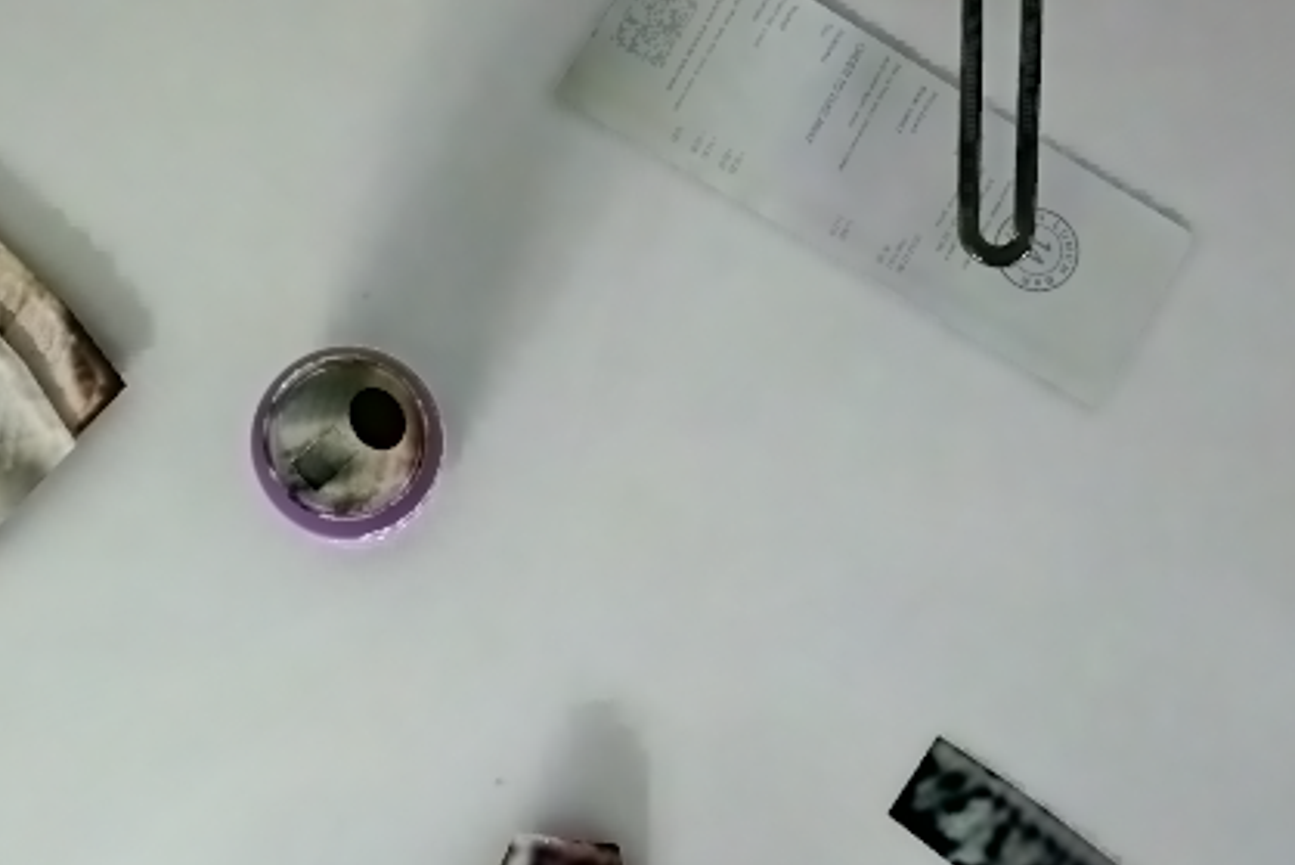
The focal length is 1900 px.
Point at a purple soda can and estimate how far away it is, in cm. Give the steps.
Position in the image: (364, 423)
Opposite edges: (348, 344), (348, 547)
Apparent size = 547 - 344 = 203 px
Physical size ≈ 6.9 cm
Depth = focal length × physical size / apparent size = 1900 × 6.9 / 203 = 64.6 cm
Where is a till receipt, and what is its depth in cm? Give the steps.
Position in the image: (887, 134)
Opposite edges: (613, 3), (1148, 314)
Apparent size = √((1148 - 613)² + (314 - 3)²) = 619 px
Physical size ≈ 24.4 cm
Depth = focal length × physical size / apparent size = 1900 × 24.4 / 619 = 74.9 cm
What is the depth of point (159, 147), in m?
0.75
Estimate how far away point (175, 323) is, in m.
0.74
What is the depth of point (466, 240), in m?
0.75
